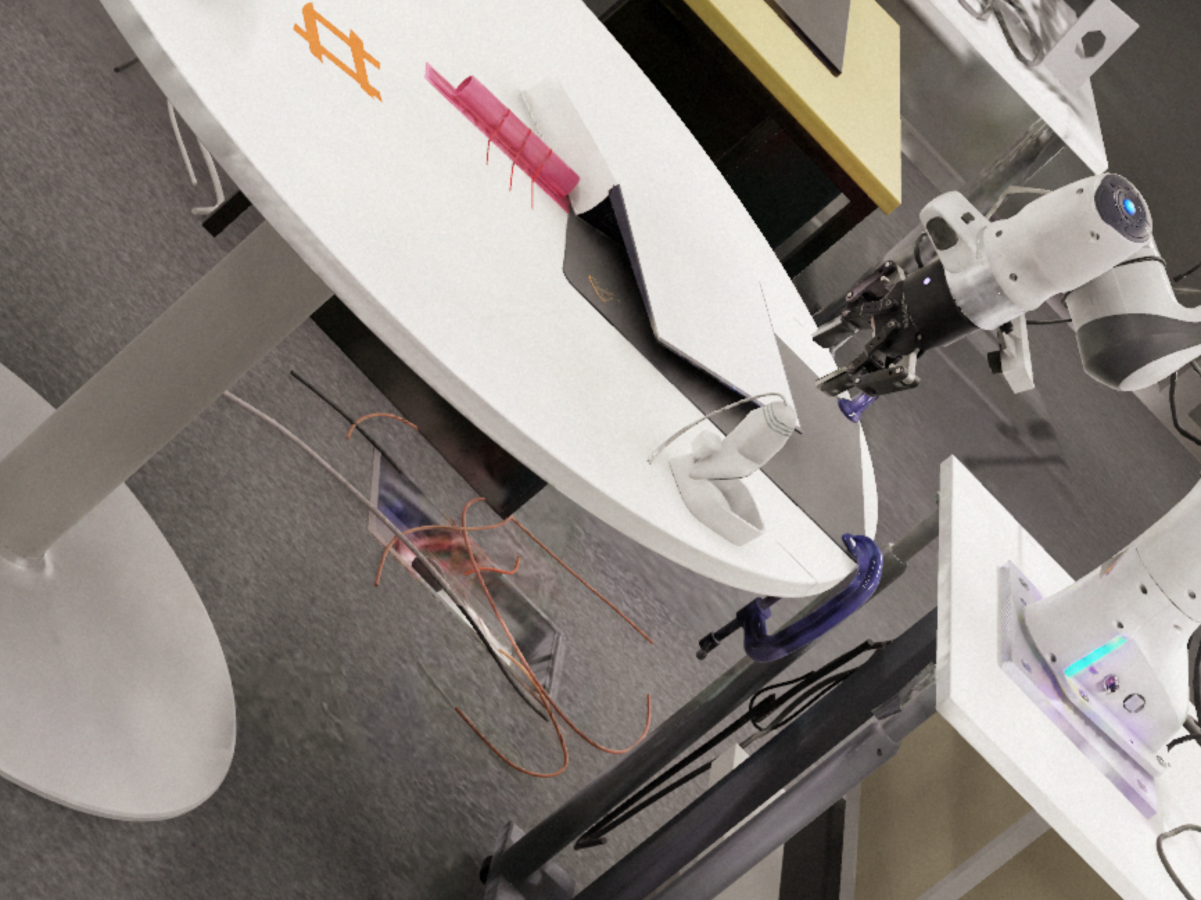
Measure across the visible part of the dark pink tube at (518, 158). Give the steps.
Physical size ≈ 19.8 cm
Endpoints: (425, 70), (569, 207)
Size in the image = sqrt((569 - 425)^2 + (207 - 70)^2) = 199 px
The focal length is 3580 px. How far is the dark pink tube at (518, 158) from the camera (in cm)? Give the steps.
Depth = focal length * physical size / size in the image = 3580 * 19.8 / 199 = 356.2 cm
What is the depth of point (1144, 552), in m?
3.67
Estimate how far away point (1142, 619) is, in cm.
365.8
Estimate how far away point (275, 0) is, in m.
3.27
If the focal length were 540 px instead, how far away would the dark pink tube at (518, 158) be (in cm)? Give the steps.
Depth = focal length * physical size / size in the image = 540 * 19.8 / 199 = 53.7 cm
